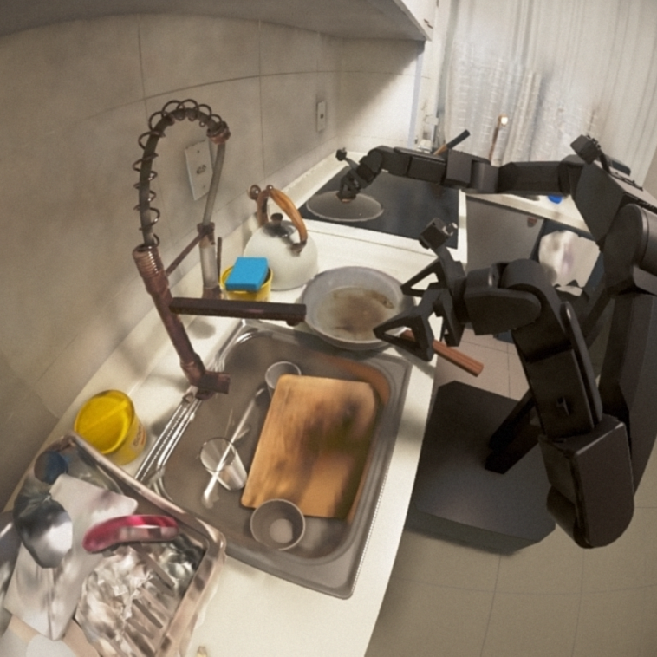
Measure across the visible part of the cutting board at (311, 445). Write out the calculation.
Real size ≈ 21.3 cm
Edge pixels: (260, 433), (365, 459)
Size in the image = √((365 − 260)² + (459 − 433)²) = 108 px
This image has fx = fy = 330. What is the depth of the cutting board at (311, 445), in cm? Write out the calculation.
Distance = focal length × real size ÷ size in the image = 330 × 21.3 ÷ 108 = 65.1 cm
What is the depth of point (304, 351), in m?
0.688
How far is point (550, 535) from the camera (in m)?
1.067
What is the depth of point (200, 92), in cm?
52.0
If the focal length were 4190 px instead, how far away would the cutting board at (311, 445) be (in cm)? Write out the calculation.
Distance = focal length × real size ÷ size in the image = 4190 × 21.3 ÷ 108 = 826.4 cm
